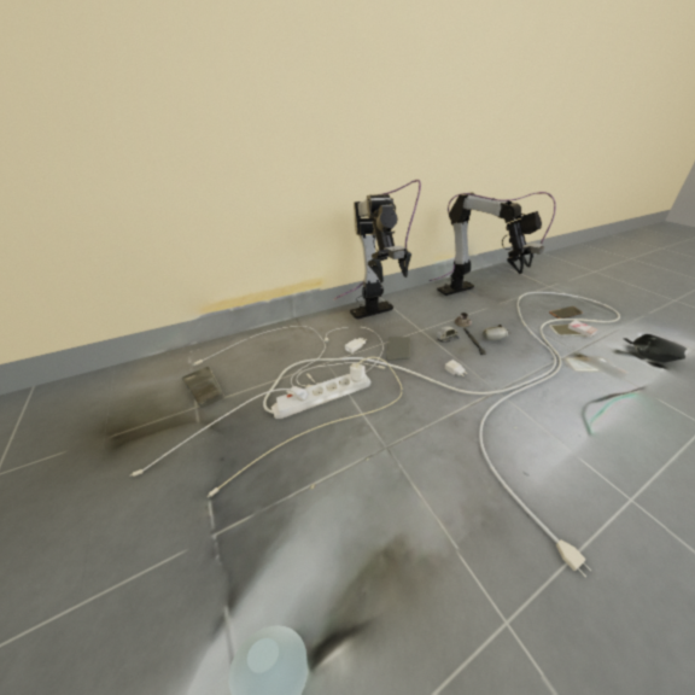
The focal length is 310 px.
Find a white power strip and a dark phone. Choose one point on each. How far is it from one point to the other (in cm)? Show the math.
White power strip: pixel (337, 387), depth ≈ 102.6 cm
Dark phone: pixel (206, 395), depth ≈ 100.6 cm
Offset in the image plane ≈ 41.6 cm
Depth offset = 102.6 - 100.6 = 2.0 cm
Distance = √(offset in the image plane² + depth offset²) = √(41.6² + 2.0²) = 41.6 cm
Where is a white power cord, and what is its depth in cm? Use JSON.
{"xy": [577, 559], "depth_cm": 65.4}
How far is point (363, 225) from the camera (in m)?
1.262
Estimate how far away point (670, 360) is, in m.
1.195
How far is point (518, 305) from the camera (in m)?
1.561
